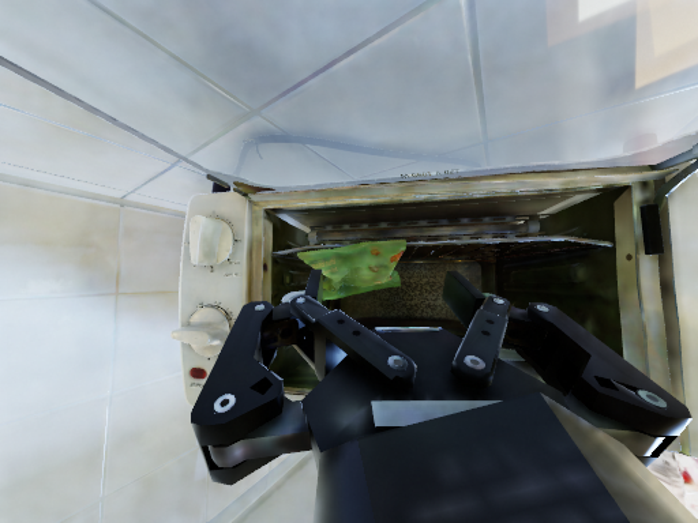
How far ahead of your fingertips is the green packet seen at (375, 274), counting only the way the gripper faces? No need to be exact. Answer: About 2 centimeters.
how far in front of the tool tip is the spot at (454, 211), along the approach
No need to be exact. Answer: About 8 centimeters.
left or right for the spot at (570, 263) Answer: Right.
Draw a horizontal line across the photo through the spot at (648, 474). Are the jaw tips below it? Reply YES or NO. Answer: NO.
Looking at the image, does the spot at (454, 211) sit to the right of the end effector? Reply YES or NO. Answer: YES.
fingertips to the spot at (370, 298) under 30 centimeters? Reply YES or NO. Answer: YES.
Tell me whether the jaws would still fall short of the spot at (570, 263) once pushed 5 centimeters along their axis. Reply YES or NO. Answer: NO.
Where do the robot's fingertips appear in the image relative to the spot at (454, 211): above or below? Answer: Below.
